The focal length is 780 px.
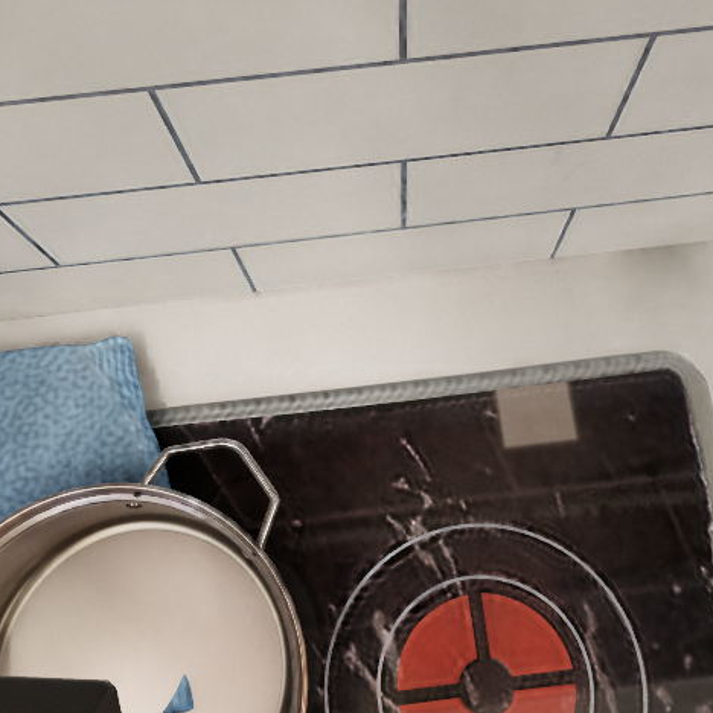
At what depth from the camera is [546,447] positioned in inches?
9.28

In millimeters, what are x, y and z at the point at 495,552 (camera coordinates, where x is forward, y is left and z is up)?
(228, -41, -58)

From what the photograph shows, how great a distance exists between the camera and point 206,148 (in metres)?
0.176

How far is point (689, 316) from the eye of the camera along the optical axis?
0.816 feet

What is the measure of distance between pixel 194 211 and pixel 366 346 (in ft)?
0.246

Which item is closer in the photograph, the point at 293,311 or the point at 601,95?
the point at 601,95

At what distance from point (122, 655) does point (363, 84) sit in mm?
167

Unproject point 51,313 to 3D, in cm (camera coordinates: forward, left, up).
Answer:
(26.1, 10.0, 1.4)

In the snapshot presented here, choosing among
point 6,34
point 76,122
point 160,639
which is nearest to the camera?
point 6,34

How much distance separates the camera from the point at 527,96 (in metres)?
0.168

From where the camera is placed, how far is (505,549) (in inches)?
8.99

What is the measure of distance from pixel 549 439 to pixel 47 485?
15.1cm

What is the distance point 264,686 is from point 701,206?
18.9cm

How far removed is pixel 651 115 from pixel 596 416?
95 mm

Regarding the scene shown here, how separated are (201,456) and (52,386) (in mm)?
51

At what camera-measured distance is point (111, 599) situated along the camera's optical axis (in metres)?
0.226

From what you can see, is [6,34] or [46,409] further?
[46,409]

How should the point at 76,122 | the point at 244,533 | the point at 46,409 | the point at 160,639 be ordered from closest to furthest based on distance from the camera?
the point at 76,122 → the point at 244,533 → the point at 160,639 → the point at 46,409

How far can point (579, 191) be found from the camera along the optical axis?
213 millimetres

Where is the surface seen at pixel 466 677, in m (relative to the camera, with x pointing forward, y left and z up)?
(0.219, -0.031, -0.091)

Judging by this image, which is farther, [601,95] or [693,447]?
[693,447]

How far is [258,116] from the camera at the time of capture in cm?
16.6

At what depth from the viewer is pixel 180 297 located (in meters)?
0.260
